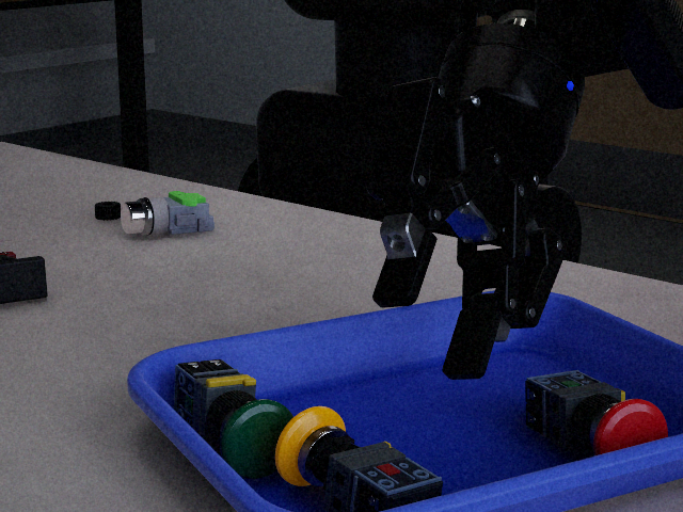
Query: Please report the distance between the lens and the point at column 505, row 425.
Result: 25.8 inches, roughly.
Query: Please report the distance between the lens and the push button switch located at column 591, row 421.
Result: 23.4 inches, roughly.
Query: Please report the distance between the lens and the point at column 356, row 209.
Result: 47.7 inches, roughly.
